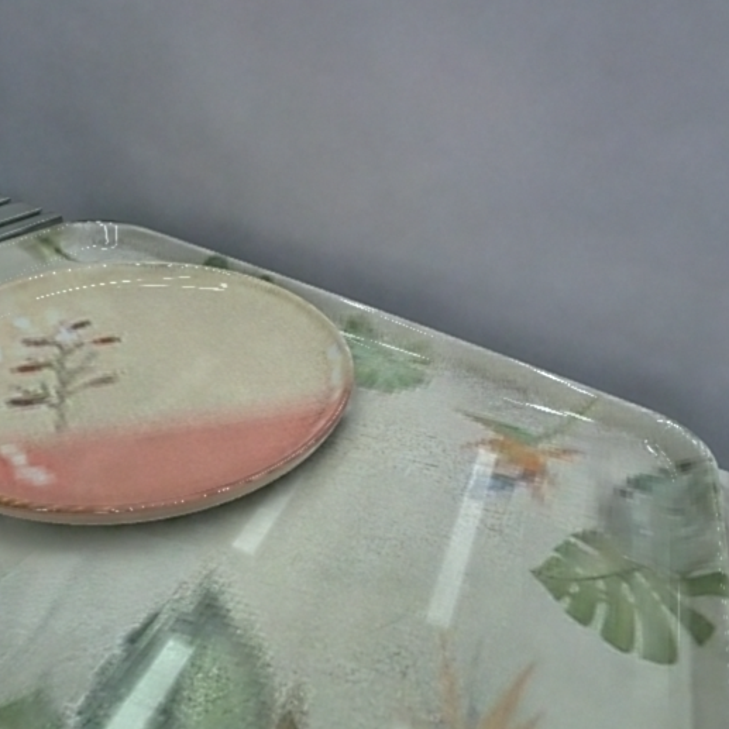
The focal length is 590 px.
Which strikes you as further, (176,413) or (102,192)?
(102,192)

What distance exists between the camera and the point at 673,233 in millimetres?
323

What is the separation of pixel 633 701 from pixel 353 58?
352 millimetres

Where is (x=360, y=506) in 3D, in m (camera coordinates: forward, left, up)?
(0.275, 0.001, -0.065)

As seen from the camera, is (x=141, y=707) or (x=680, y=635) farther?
(x=680, y=635)

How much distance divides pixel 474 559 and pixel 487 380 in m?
0.135

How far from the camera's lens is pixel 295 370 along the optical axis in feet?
1.120

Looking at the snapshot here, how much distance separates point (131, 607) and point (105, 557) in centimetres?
2.6

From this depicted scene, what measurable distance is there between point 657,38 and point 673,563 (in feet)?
0.855

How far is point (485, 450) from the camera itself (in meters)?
0.317

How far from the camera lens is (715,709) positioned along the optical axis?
7.91 inches

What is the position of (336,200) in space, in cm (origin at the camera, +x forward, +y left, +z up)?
(39.9, 1.7, 10.9)

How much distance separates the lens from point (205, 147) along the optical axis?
419 millimetres

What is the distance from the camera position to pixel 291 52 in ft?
1.193

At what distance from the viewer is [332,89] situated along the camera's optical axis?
1.195 feet

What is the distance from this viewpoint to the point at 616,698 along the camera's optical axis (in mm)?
212

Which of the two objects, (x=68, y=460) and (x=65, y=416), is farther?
(x=65, y=416)
